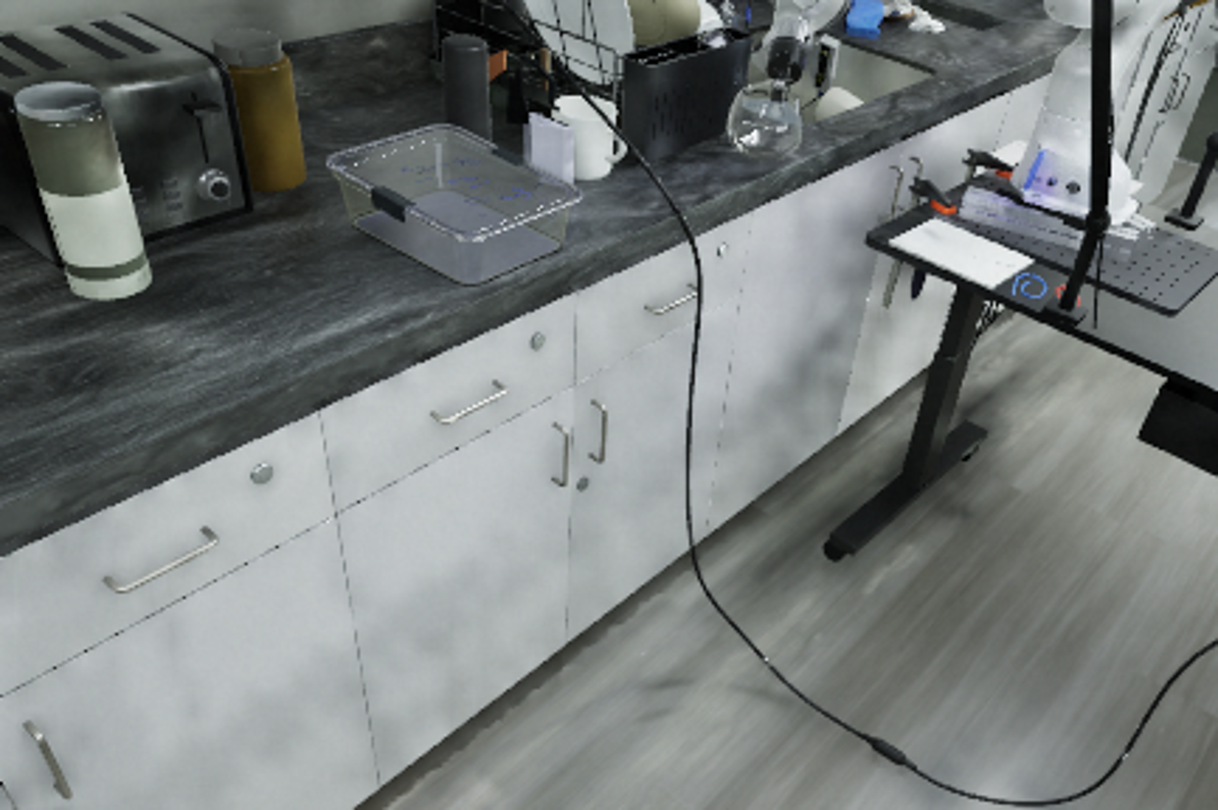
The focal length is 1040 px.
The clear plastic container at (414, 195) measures 0.29 meters across.
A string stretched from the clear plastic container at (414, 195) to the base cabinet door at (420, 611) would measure 0.56 meters.
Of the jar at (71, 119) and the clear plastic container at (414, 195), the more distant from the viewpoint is the clear plastic container.
